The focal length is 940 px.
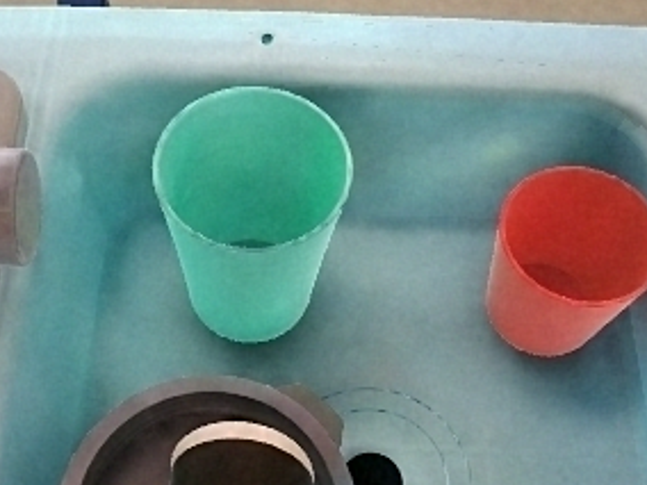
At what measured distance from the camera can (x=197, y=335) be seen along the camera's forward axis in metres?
0.287

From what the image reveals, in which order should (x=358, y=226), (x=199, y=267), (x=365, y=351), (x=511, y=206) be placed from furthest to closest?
(x=358, y=226)
(x=365, y=351)
(x=511, y=206)
(x=199, y=267)

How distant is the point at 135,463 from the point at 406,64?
137 millimetres

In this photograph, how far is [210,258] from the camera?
0.232 meters

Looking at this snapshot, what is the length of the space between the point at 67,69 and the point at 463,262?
5.41 inches

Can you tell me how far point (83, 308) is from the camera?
0.890 feet

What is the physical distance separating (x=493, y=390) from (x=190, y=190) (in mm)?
109

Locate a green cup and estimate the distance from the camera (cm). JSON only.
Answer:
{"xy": [290, 165], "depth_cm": 26.7}

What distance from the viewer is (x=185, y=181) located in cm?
25.9

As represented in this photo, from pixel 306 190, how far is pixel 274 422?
7.5cm

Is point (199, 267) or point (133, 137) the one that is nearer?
point (199, 267)

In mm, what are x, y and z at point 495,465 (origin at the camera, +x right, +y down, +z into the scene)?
(49, 64, 275)

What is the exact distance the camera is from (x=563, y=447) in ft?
0.915

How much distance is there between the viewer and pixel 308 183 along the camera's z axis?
26.7 cm

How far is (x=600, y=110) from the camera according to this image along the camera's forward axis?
0.278m

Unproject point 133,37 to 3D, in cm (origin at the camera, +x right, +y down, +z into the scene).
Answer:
(-5.6, -6.0, 27.4)

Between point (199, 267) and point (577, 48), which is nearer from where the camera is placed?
point (199, 267)

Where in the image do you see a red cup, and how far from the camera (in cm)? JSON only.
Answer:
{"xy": [547, 251], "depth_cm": 30.0}

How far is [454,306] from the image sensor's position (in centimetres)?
29.9
